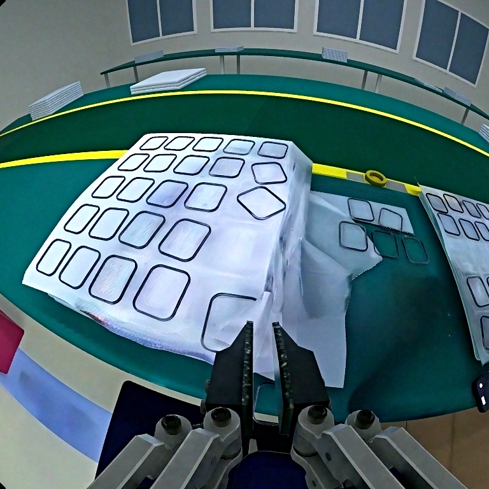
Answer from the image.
- need to line up on the white rectangular sheet seen at (463,248), how much each way
Measure in millimeters.
= 289 right, then 10 up
- Before approaching the point at (342,148), how far must I move horizontally and vertically to be lined up (millimeters)?
= 172 right, then 161 up
- For alignment with the point at (242,139), what lateral step should the arm take (millimeters)?
= 21 left
- Tell me how much farther the gripper must advance to line up with the white rectangular sheet seen at (463,248). Measure in millimeters. Number only.
= 131
- How deep is the point at (162,164) relative to the fingertips, in the gripper's pointing direction (millimeters)? Number only.
= 188
- My hand camera: how far up or down to the point at (242,139) from my aim (millimeters)?
= 146 up
